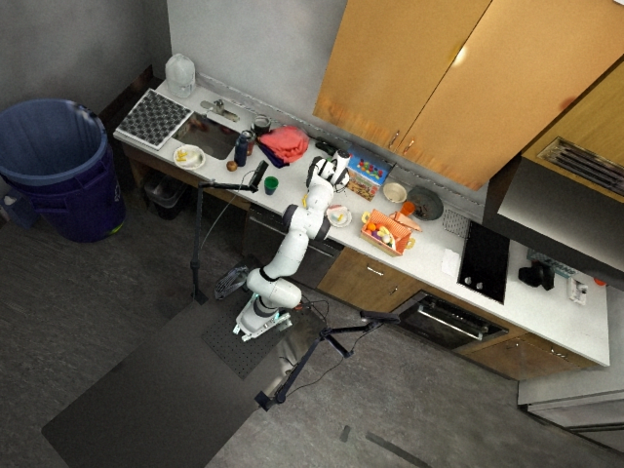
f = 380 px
Checking: how far is the checkered container near (377, 217) from my camera right now (feet)?
approximately 7.4 ft

How wide is the checker board near (164, 113), so I know how far to open the claw (feet)?
approximately 0.9 ft

I need to know which of the checker board near (164, 113) and the cabinet door near (391, 56) is farther from the camera.
the checker board

